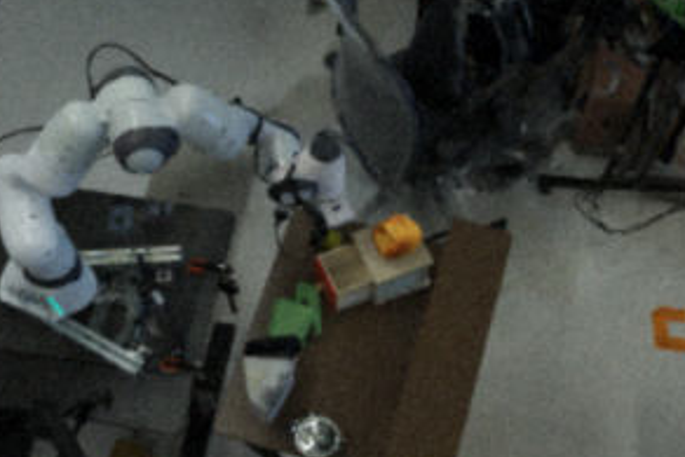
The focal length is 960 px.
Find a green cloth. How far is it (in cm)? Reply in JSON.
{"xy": [303, 324], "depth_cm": 226.8}
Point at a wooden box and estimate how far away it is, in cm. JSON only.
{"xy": [378, 282], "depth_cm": 222.0}
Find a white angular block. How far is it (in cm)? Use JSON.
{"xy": [263, 378], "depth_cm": 209.5}
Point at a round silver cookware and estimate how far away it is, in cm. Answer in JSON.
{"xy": [313, 432], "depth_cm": 214.6}
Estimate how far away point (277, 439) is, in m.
2.175
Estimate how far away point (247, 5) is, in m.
3.612
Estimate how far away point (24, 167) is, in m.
1.827
